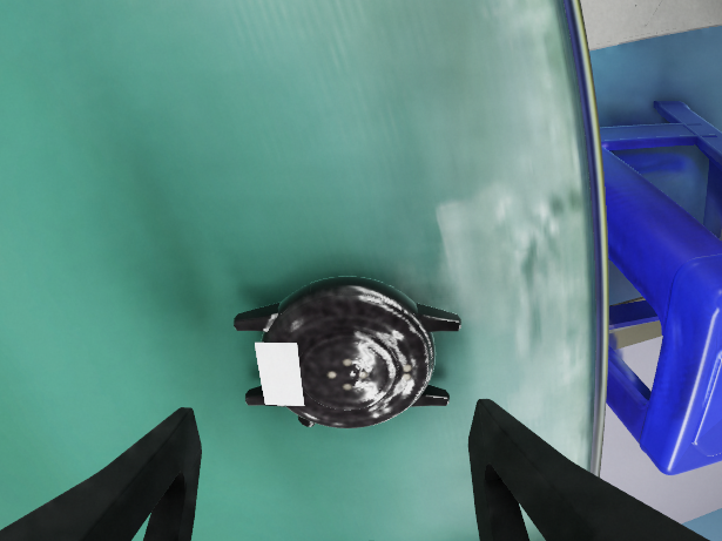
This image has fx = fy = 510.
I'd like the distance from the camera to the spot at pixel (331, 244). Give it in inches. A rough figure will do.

Roughly 5 in.

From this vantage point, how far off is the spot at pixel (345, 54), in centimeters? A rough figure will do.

Somewhere near 10 cm.

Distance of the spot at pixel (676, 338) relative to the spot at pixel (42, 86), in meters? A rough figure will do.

Just about 0.50 m.

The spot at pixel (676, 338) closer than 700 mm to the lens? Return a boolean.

True

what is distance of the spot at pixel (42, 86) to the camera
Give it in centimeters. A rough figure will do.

Roughly 10 cm.

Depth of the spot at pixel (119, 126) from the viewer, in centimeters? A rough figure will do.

Estimated at 11 cm.

